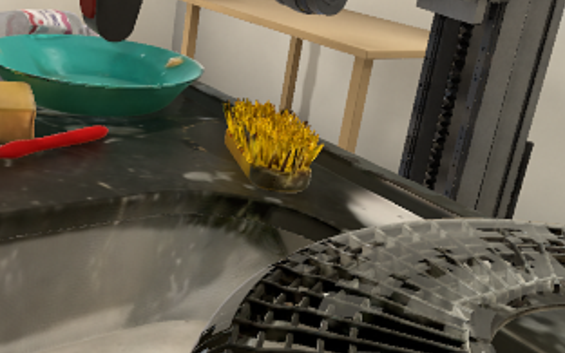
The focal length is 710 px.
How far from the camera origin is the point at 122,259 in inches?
19.69

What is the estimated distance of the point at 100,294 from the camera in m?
0.496

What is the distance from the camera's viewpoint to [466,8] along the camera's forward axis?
0.921 m

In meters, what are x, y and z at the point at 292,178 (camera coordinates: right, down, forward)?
(0.007, 0.001, 0.535)

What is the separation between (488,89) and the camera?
3.127 ft

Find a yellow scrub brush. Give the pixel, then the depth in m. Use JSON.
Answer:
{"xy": [277, 149], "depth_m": 0.532}

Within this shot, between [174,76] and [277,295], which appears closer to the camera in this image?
[277,295]

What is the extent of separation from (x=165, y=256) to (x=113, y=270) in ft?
0.140

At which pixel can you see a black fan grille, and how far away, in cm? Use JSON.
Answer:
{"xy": [373, 277], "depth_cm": 30.7}

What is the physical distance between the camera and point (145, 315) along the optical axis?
0.527m

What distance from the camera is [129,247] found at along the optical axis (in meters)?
0.502

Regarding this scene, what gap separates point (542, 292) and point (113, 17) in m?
0.288

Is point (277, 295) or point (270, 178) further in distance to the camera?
point (270, 178)

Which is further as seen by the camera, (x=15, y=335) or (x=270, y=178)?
(x=270, y=178)

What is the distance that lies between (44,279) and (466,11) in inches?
26.07

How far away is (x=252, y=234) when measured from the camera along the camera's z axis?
53.1 centimetres

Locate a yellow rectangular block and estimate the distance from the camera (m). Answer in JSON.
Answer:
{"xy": [11, 105], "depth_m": 0.527}

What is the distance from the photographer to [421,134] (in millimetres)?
1091

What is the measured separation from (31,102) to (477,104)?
614mm

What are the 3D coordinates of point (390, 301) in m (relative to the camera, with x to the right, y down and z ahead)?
(0.041, 0.049, 0.288)
